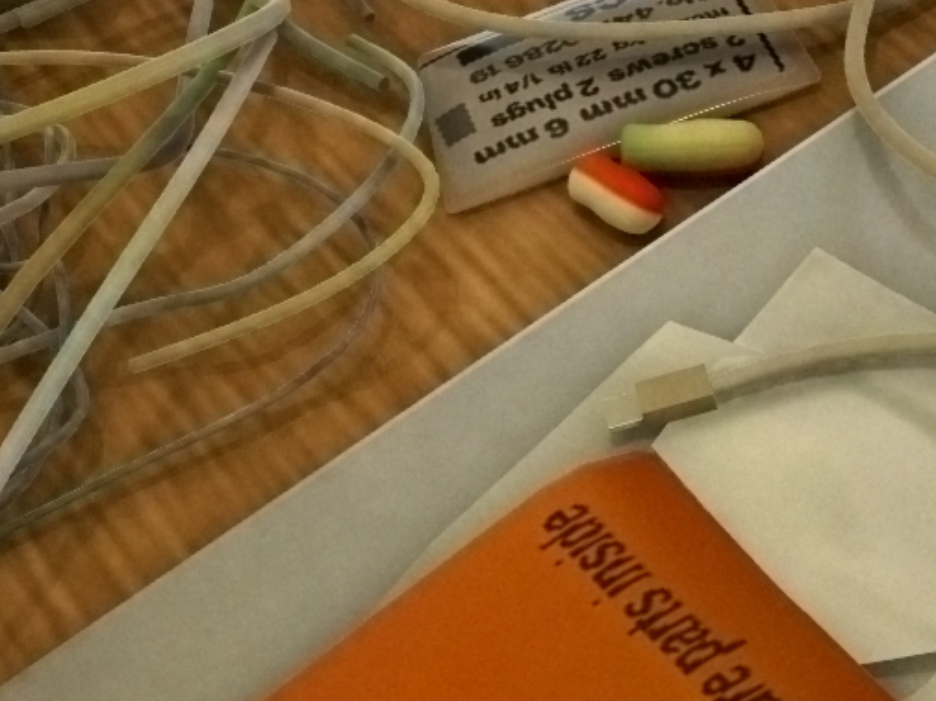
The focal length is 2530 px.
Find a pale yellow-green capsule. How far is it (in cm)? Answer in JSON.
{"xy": [708, 147], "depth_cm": 51.0}
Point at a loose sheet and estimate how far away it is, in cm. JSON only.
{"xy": [857, 492], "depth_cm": 42.8}
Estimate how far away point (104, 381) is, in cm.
52.2
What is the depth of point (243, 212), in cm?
54.5
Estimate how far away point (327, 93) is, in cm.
56.4
